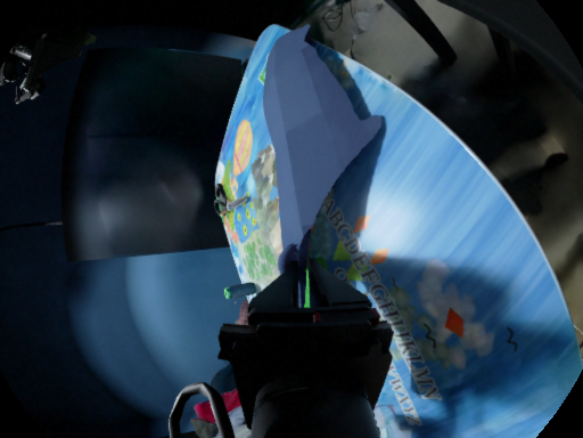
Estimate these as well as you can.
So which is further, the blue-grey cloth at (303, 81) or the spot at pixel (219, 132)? spot at pixel (219, 132)
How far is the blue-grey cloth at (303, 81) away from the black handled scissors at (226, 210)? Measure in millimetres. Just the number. 307
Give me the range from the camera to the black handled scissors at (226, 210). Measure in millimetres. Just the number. 428
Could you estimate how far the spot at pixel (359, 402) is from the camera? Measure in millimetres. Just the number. 69
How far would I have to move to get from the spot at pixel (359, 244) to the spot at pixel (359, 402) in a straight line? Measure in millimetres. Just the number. 122
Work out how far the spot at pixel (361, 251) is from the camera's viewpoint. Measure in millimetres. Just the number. 173
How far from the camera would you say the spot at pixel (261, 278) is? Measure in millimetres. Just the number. 339
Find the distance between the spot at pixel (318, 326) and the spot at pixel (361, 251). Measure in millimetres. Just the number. 99
